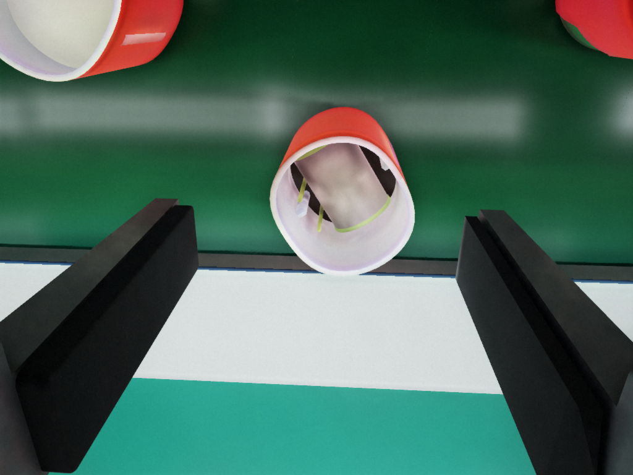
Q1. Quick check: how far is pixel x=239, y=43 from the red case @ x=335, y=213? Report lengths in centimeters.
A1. Straight line: 4.9 centimeters.

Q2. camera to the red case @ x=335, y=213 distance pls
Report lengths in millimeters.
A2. Estimated at 116 millimeters.

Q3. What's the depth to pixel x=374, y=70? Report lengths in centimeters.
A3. Somewhere near 12.0 centimeters.

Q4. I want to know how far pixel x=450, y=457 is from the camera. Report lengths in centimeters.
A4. About 16.4 centimeters from the camera.

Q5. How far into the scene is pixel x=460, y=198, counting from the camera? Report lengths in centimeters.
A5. That's 13.3 centimeters.

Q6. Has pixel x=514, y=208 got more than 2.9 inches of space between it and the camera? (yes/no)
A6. yes

